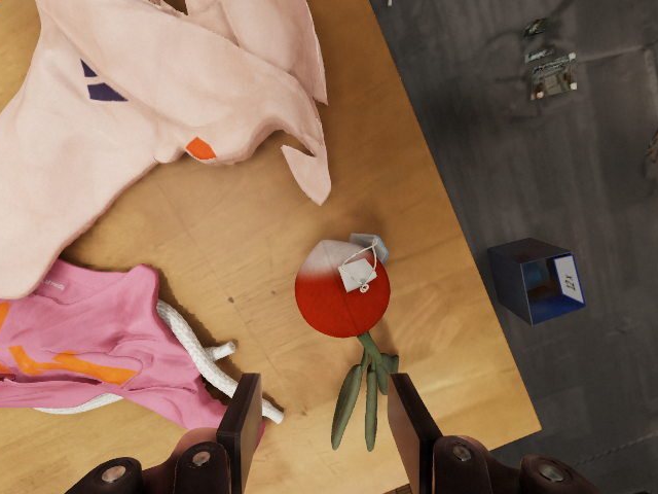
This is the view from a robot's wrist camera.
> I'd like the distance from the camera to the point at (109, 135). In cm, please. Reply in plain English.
Roughly 23.1 cm.
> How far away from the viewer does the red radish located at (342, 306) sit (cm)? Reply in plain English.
22.0 cm from the camera.
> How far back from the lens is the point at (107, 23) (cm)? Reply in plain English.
I'd estimate 18.6 cm.
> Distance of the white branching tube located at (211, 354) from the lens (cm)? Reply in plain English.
The white branching tube located at (211, 354) sits about 29.5 cm away.
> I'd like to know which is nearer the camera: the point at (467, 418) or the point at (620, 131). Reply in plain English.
The point at (467, 418), it seems.
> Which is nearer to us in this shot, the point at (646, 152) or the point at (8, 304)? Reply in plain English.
The point at (8, 304), I think.
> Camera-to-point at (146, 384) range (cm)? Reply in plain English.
The point at (146, 384) sits about 27.2 cm away.
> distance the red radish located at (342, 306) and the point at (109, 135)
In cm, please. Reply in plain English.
That's roughly 22.2 cm.
